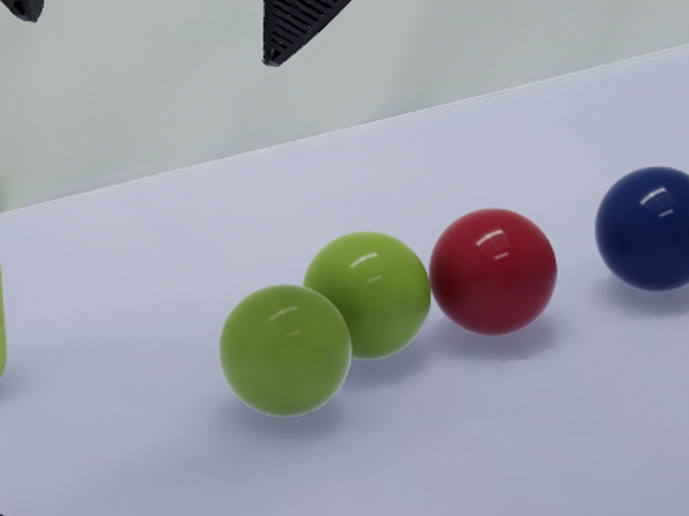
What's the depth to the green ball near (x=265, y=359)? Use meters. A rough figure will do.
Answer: 1.09 metres.
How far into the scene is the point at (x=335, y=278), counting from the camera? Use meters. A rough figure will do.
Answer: 1.13 metres.
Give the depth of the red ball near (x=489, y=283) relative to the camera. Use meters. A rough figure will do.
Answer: 1.13 metres.
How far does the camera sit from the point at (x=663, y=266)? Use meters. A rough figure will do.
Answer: 1.16 metres.
